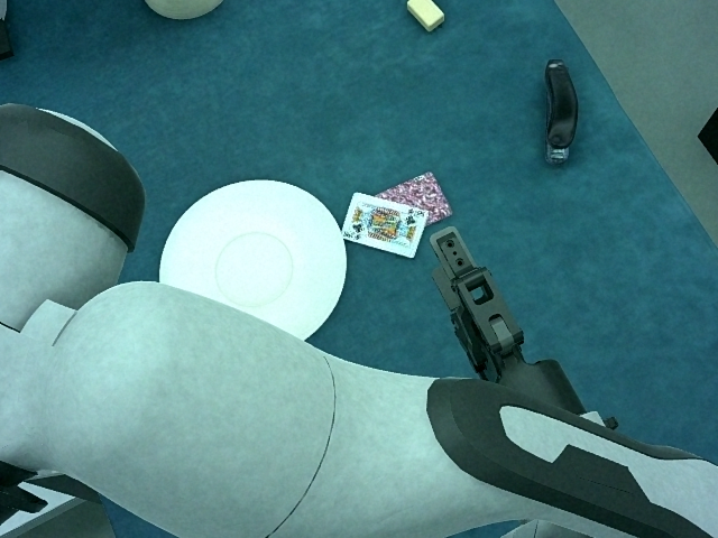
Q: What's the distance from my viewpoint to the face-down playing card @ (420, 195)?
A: It's roughly 111.5 centimeters from the lens.
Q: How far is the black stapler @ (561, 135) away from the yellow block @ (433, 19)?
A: About 21.8 centimeters.
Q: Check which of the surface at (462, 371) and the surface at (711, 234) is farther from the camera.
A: The surface at (711, 234) is the more distant one.
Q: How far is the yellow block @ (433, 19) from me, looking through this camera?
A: The depth is 116.9 centimeters.
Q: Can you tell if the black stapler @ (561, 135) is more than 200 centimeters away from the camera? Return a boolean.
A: False
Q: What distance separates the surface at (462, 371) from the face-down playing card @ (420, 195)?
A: That's roughly 20.2 centimeters.
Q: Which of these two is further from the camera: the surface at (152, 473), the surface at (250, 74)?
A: Looks like the surface at (250, 74).
